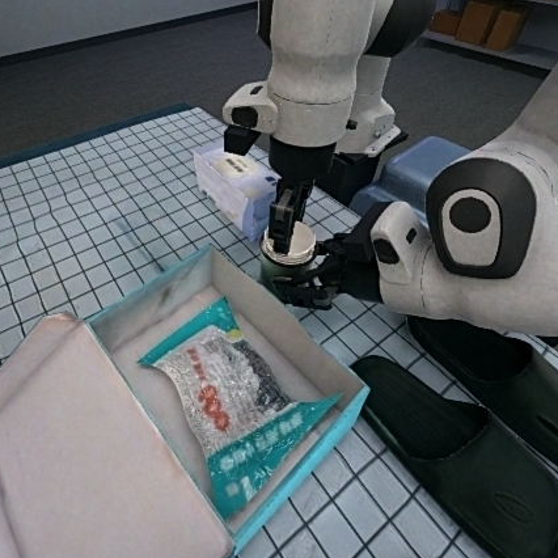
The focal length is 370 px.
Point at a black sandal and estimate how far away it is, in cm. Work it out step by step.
Location: (483, 478)
Endpoints: (440, 508), (514, 435)
Span in pixels = sqrt((514 - 440)^2 + (508 - 435)^2) = 104 px
Physical span ≈ 10.7 cm
Distance = focal length * physical span / span in pixels = 370 * 10.7 / 104 = 38.1 cm
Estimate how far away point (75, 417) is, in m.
0.40
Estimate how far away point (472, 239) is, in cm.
32.8
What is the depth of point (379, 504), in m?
0.40
